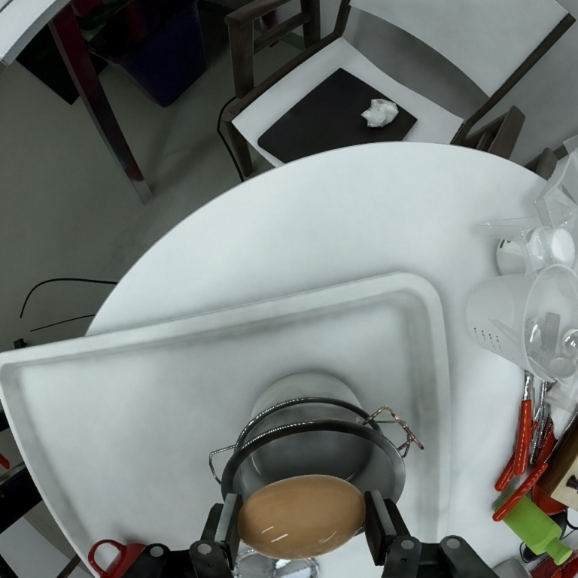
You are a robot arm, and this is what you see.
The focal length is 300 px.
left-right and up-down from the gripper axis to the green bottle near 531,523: 10.1 inches right; 5.7 inches down
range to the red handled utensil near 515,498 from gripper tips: 11.1 inches
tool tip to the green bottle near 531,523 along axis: 1.7 inches
